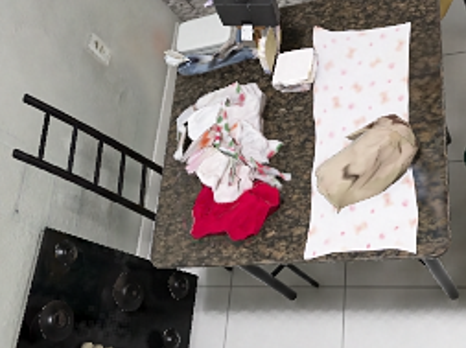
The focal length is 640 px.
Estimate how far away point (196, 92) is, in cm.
188.2
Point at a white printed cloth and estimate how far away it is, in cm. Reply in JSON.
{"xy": [358, 59], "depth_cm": 166.1}
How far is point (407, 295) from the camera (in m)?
2.13
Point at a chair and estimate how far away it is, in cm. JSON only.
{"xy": [50, 109], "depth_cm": 174.8}
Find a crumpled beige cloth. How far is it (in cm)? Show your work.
Location: (354, 166)
Edges: (323, 195), (411, 129)
Span in pixels = sqrt((411 - 323)**2 + (195 - 129)**2) = 110 px
Physical span ~ 25.0 cm
Distance = focal length * physical span / span in pixels = 640 * 25.0 / 110 = 145.5 cm
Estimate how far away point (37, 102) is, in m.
1.72
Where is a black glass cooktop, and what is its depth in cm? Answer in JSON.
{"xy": [129, 328], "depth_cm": 225.6}
